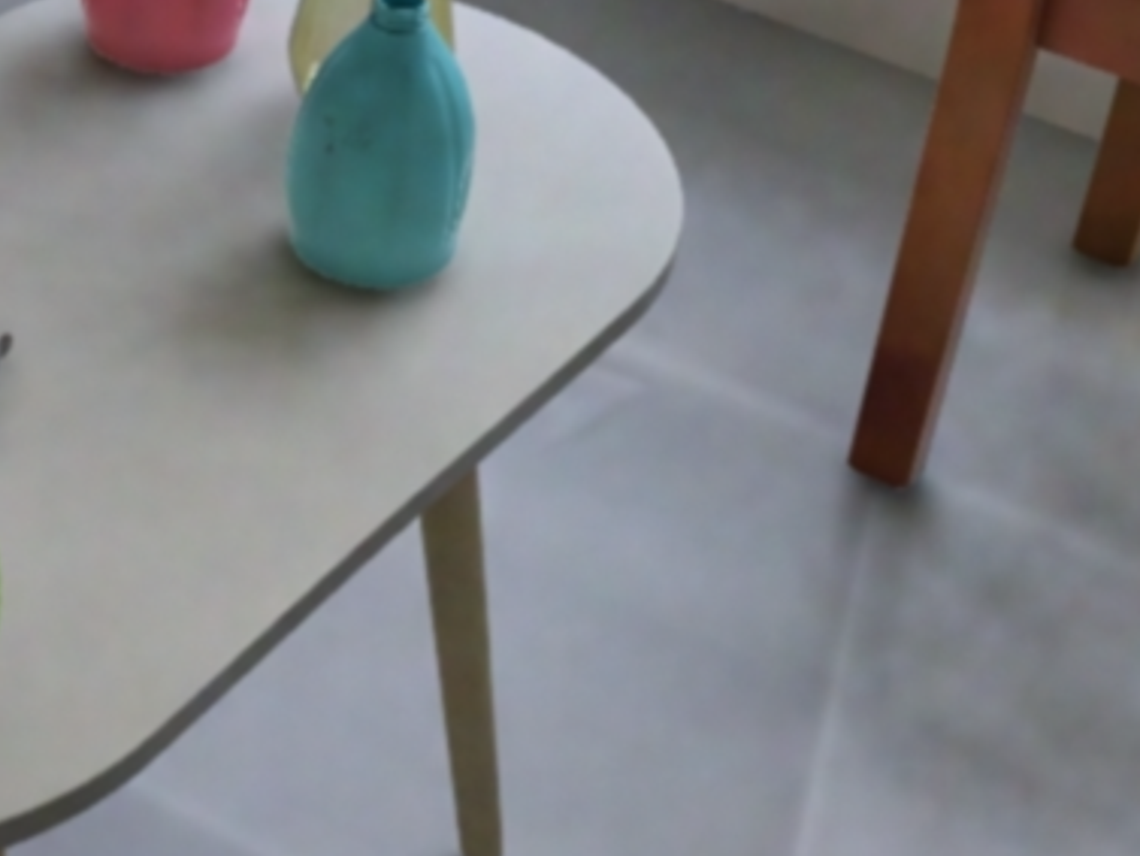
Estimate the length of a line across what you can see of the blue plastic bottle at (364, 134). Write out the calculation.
Actual size ≈ 8.5 cm
Endpoints: (293, 124), (474, 150)
Apparent size = √((474 − 293)² + (150 − 124)²) = 183 px
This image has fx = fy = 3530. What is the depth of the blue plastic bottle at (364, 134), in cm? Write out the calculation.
Depth = focal length × actual size ÷ apparent size = 3530 × 8.5 ÷ 183 = 164.0 cm
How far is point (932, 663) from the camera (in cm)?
210.5
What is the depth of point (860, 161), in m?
2.603
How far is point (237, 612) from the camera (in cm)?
146.1
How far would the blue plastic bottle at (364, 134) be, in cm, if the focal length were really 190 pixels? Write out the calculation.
Depth = focal length × actual size ÷ apparent size = 190 × 8.5 ÷ 183 = 8.8 cm
